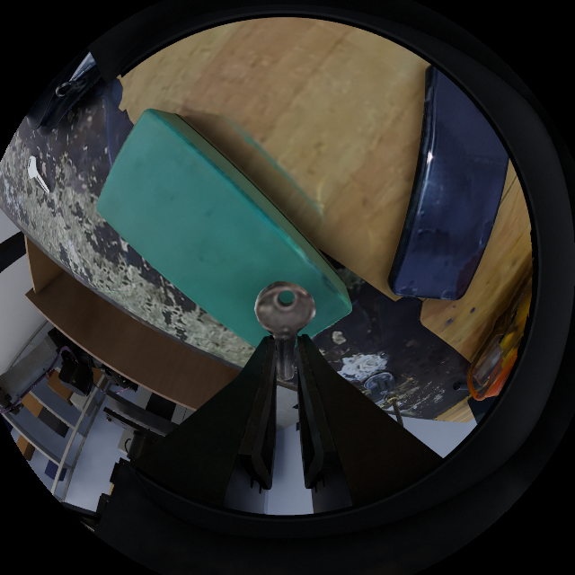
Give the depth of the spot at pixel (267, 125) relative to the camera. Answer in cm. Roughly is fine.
Close to 9 cm.

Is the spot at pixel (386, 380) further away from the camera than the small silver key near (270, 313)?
Yes.

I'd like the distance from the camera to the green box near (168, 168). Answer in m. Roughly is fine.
0.07 m.

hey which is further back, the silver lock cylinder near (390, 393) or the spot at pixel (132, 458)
The spot at pixel (132, 458) is further.

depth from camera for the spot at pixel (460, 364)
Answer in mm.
210 mm.

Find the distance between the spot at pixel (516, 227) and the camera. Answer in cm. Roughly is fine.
It's 11 cm away.

